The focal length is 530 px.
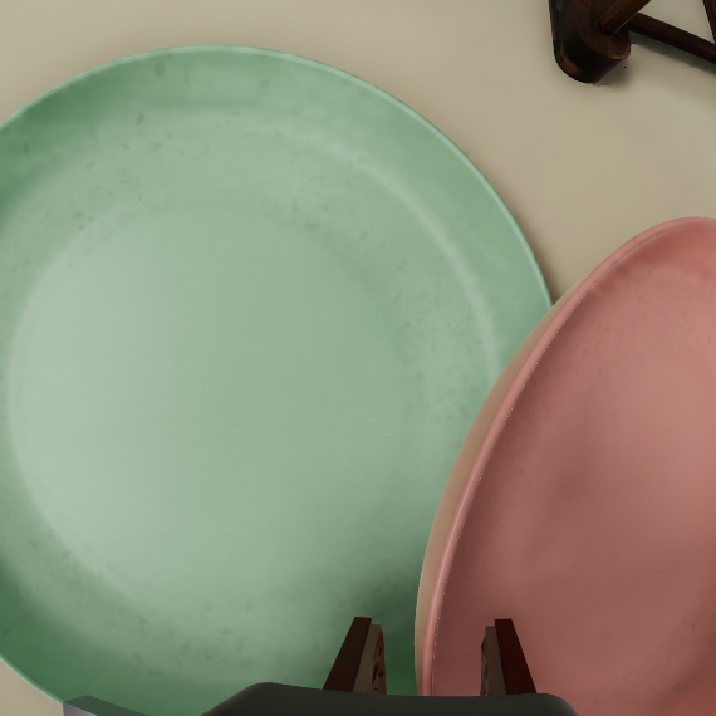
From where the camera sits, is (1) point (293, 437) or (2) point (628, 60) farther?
(2) point (628, 60)

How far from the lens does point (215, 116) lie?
14.0 cm

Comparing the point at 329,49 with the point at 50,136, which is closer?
the point at 50,136

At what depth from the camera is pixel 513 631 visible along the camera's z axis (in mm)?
90

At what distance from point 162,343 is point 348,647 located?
0.307ft

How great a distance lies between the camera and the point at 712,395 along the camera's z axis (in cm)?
15.5

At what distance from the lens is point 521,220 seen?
6.44 inches

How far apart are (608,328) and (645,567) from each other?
83mm

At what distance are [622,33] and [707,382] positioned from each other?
0.135 m

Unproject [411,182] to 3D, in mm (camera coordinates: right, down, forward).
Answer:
(15, -50, 145)

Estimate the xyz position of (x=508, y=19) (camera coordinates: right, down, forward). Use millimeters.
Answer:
(54, -130, 167)

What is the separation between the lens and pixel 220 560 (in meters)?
0.141

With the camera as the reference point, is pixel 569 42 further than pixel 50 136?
Yes

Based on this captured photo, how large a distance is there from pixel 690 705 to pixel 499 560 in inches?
5.18

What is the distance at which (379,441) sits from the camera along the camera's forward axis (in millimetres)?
149

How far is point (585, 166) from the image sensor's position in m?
0.168

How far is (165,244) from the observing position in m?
0.143

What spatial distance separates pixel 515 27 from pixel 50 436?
21.4cm

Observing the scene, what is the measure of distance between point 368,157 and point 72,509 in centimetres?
13.5

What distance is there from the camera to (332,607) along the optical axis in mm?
144

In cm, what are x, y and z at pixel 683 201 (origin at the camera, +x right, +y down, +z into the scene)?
(12.9, -6.1, 17.5)
